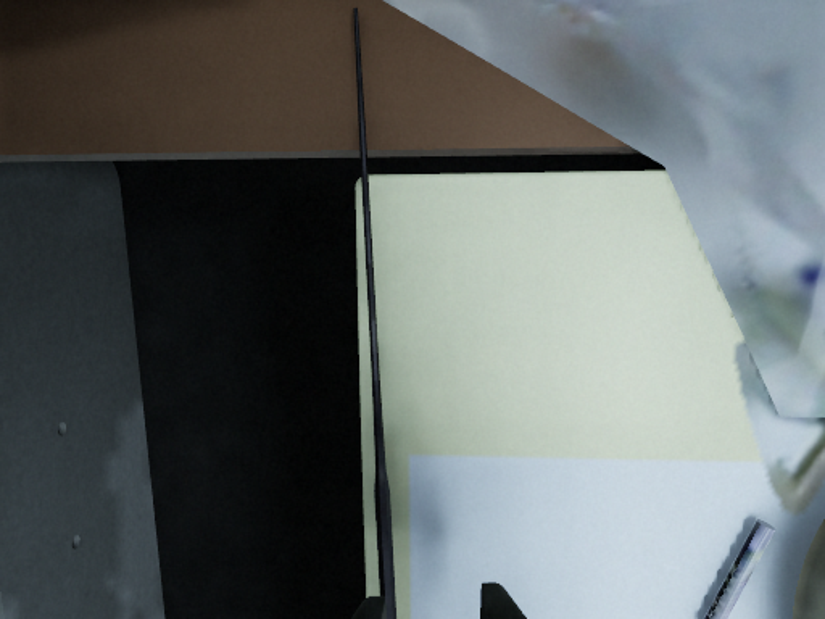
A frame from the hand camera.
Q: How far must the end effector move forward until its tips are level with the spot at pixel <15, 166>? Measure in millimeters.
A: 326 mm ahead.
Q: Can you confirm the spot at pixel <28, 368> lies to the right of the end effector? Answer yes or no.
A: No.
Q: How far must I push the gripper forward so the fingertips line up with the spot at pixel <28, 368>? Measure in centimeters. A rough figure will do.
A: Roughly 29 cm.
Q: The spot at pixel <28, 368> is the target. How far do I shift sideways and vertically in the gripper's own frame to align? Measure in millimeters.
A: Move the gripper 245 mm to the left and 87 mm down.
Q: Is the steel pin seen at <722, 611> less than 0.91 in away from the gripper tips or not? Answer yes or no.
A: No.
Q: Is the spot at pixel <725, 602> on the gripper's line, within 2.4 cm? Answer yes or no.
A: No.
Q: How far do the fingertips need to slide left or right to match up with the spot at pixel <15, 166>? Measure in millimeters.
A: About 251 mm to the left.
